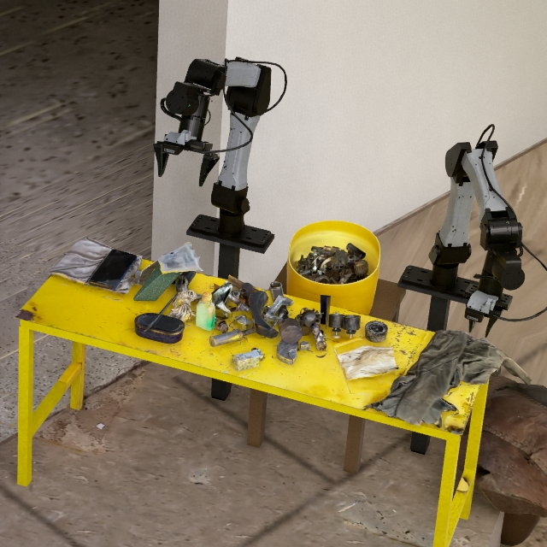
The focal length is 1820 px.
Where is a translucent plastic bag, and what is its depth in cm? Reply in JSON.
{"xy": [167, 262], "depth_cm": 433.2}
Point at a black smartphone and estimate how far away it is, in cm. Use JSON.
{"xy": [108, 273], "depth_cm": 439.5}
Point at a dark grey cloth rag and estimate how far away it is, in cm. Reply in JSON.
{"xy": [460, 358], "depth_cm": 422.9}
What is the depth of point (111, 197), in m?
5.655
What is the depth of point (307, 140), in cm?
513.5
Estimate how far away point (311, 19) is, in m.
4.902
